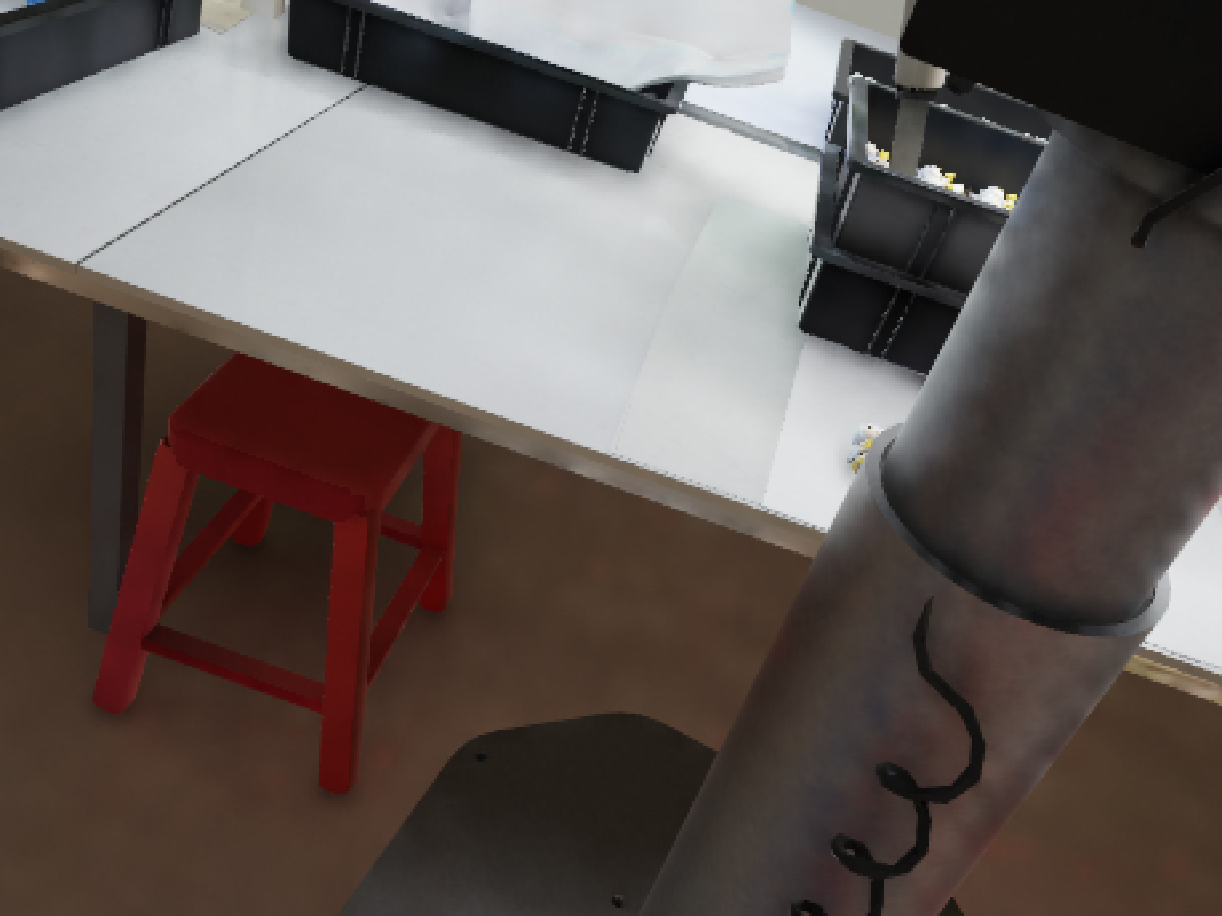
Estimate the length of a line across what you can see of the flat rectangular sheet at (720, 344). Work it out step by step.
True span: about 12.9 cm
Edges: (657, 323), (795, 369)
Span in the image = sqrt((795 - 657)^2 + (369 - 323)^2) = 145 px
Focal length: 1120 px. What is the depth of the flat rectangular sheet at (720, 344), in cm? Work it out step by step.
Depth = focal length * true span / span in the image = 1120 * 12.9 / 145 = 99.6 cm
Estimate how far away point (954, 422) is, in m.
0.49
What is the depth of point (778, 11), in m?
1.26
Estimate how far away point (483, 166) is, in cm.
115.7
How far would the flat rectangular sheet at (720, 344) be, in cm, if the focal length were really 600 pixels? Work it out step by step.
Depth = focal length * true span / span in the image = 600 * 12.9 / 145 = 53.4 cm
